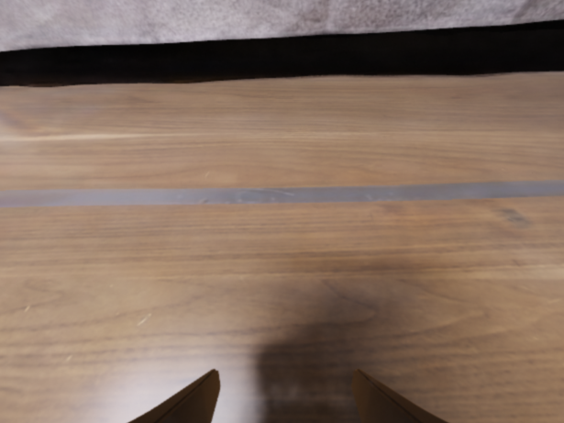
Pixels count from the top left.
Estimate, in the real 3D scene, the distance from the spot at pixel 98,111 to the spot at pixel 503,270.
Approximately 18.9 inches.
please estimate depth for the spot at pixel 206,91
Approximately 12.0 inches.
Say whether the spot at pixel 183,172 is located less than 10 inches from the camera that shot this. (yes/no)
Yes.
Camera-to-spot at pixel 98,111 range?
Approximately 10.9 inches.
Depth of the spot at pixel 503,270 from the viewer?
Approximately 5.6 inches.
What distance is the spot at pixel 231,43 from the camera at?
Approximately 12.5 inches.
is the spot at pixel 469,130 further away than 15 inches from cam
(yes/no)
No.
What's the range from the camera to the spot at pixel 99,161?
Approximately 8.6 inches.
